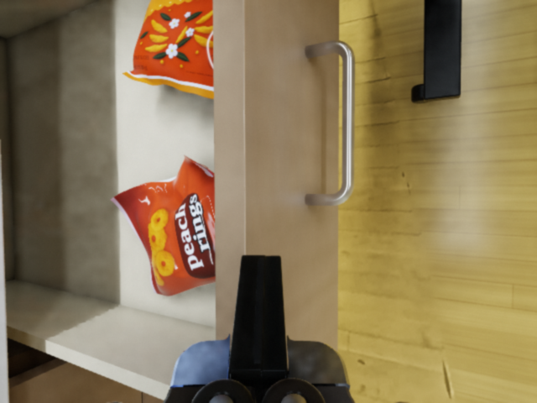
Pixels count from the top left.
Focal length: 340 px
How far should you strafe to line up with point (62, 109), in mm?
262 mm left
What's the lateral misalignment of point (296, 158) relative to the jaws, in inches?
0.8 in right
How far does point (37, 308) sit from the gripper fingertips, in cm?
approx. 39.6 cm
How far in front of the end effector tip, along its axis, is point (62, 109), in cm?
approx. 35.9 cm
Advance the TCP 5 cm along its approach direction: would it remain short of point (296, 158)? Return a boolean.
true
